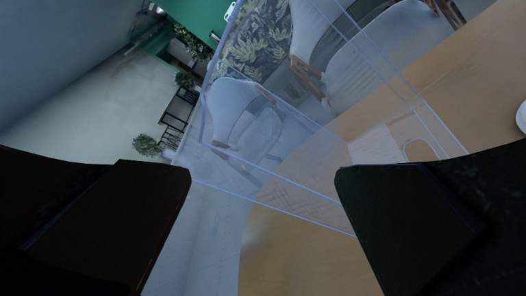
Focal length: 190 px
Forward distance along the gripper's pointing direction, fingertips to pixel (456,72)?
25.5 centimeters.
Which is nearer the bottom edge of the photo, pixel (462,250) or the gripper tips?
Pixel (462,250).
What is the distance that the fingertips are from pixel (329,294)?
33.6 centimeters.
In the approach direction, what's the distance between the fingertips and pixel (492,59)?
23.3 centimeters.
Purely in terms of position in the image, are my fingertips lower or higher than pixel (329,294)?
Higher.
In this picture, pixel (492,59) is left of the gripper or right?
Right.
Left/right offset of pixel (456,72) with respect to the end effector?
Right by 33.0 centimeters.
